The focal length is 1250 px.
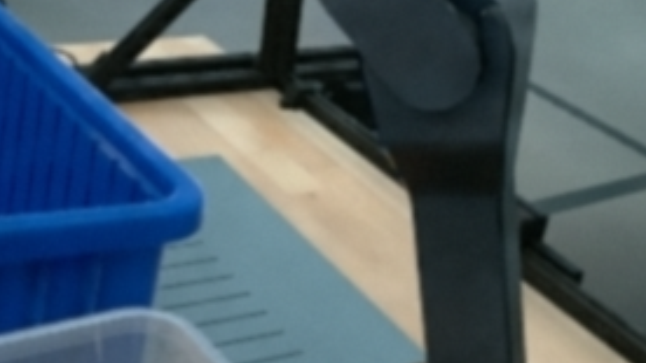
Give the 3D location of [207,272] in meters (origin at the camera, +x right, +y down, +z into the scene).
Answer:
(-0.096, 0.076, 1.043)

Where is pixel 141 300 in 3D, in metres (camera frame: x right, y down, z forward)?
(-0.106, 0.069, 0.735)

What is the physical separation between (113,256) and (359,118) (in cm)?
83.9

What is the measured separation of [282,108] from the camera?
4.608ft

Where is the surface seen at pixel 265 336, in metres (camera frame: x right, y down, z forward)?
(-0.044, 0.119, 0.969)

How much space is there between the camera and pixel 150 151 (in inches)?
30.31

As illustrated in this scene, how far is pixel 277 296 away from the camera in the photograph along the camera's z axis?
3.353 ft

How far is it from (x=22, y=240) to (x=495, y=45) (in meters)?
0.319

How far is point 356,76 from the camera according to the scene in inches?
59.71

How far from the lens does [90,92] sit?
0.844m

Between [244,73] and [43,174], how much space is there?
592 millimetres

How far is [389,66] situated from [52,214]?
29.6 cm

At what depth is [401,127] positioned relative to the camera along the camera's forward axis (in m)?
0.445

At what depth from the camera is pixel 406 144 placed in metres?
0.447

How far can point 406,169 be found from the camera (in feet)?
1.506

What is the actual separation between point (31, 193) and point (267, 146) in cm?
44.1

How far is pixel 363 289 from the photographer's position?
1.059 m
